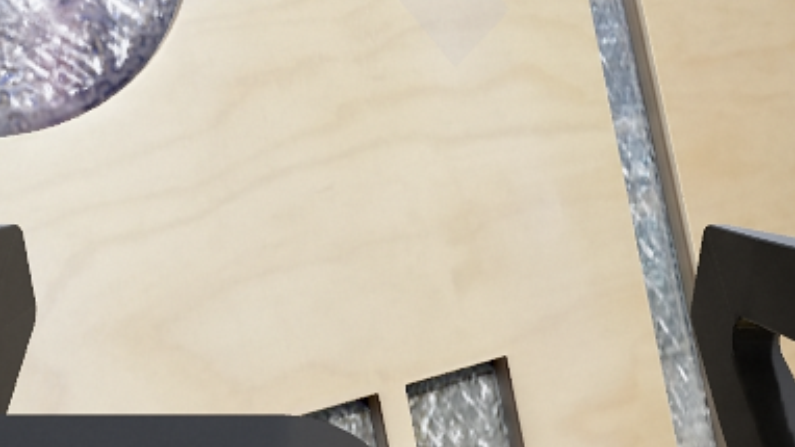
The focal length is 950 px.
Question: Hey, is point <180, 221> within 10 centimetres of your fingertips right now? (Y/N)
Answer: N

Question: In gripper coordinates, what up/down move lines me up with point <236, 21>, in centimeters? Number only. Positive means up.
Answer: -5.1

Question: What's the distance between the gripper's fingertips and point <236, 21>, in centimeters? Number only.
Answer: 33.3

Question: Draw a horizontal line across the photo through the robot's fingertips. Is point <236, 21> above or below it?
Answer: above

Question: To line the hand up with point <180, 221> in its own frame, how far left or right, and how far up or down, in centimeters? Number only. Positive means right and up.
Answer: -8.8, -12.5

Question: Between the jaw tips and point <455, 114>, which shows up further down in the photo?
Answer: the jaw tips

